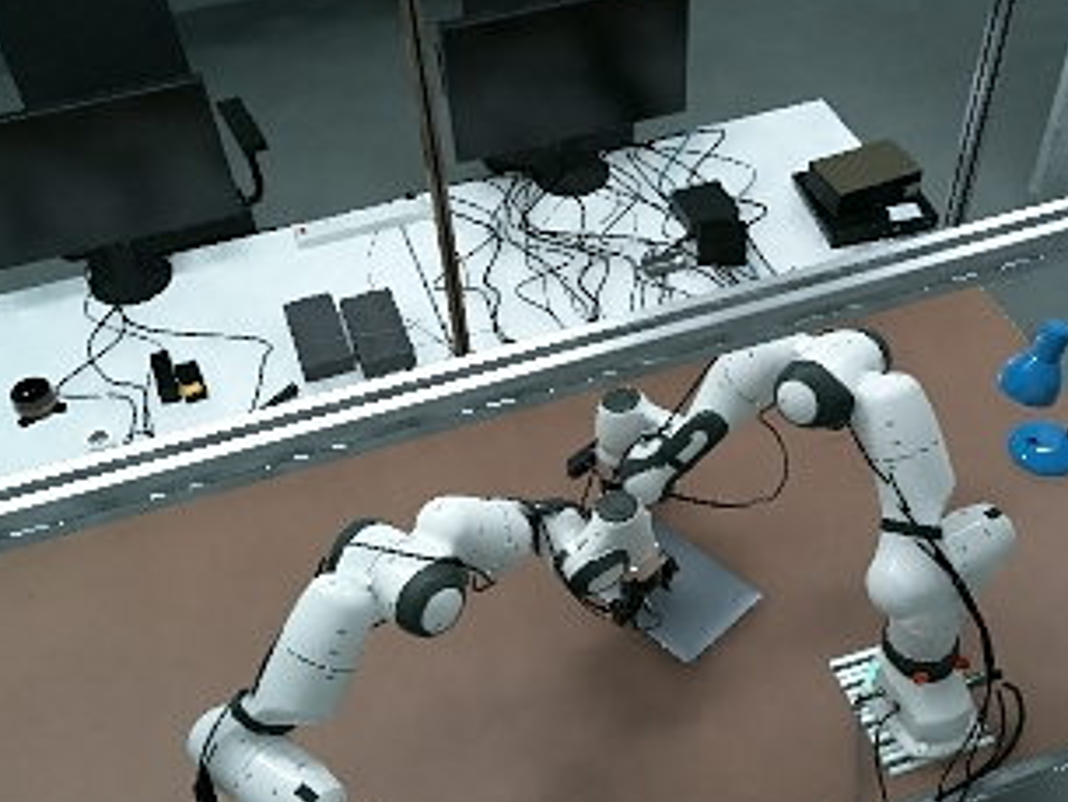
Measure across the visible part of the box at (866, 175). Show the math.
Physical size ≈ 25.4 cm
Edge pixels: (814, 192), (916, 161)
Size in pixels = √((916 - 814)² + (192 - 161)²) = 107 px
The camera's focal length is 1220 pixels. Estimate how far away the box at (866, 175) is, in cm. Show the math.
Distance from the camera = focal length × physical size / size in pixels = 1220 × 25.4 / 107 = 289.6 cm
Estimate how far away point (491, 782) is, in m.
2.055
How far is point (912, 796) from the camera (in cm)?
201.2
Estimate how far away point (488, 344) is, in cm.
275.5
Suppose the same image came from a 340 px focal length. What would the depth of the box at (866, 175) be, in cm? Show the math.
Distance from the camera = focal length × physical size / size in pixels = 340 × 25.4 / 107 = 80.7 cm
